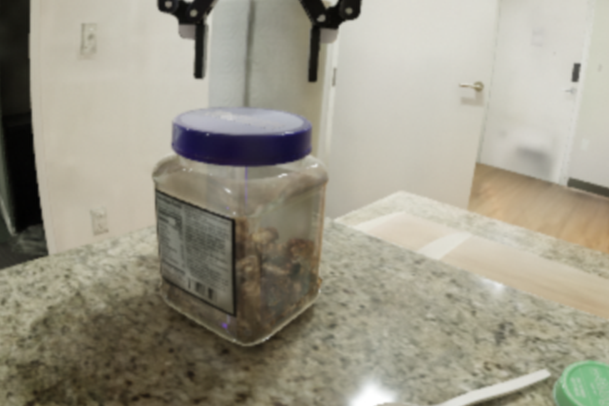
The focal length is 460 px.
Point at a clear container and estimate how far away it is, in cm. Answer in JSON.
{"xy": [206, 239], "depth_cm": 33.2}
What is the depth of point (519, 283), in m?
0.652
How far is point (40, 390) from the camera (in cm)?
25.8
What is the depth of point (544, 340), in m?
0.380
